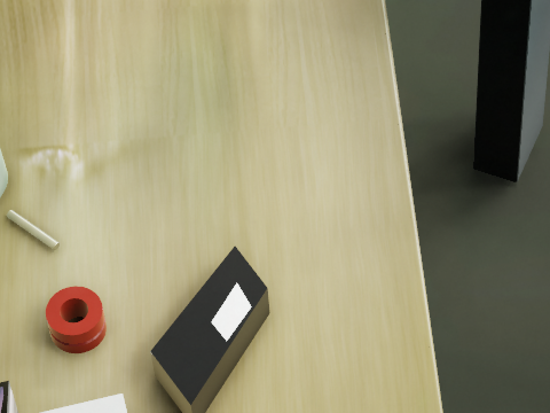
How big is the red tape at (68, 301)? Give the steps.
Actual size ≈ 5.6 cm
Opposite edges: (68, 286), (84, 351)
Size in the image = √((84 − 68)² + (351 − 286)²) = 67 px
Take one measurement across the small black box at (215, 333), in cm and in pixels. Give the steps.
Actual size ≈ 12.2 cm
Opposite edges: (168, 393), (260, 278)
Size in the image = √((260 − 168)² + (393 − 278)²) = 147 px
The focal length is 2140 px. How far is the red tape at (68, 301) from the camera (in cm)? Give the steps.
Distance from the camera = focal length × actual size / size in the image = 2140 × 5.6 / 67 = 178.9 cm
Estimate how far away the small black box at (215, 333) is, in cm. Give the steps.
Distance from the camera = focal length × actual size / size in the image = 2140 × 12.2 / 147 = 177.6 cm
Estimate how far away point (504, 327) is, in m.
2.61
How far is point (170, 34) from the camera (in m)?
1.98
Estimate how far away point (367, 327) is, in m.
1.79
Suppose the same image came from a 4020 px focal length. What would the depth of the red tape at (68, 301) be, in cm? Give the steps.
Distance from the camera = focal length × actual size / size in the image = 4020 × 5.6 / 67 = 336.0 cm
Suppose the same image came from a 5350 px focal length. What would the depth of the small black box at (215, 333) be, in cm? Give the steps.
Distance from the camera = focal length × actual size / size in the image = 5350 × 12.2 / 147 = 444.0 cm
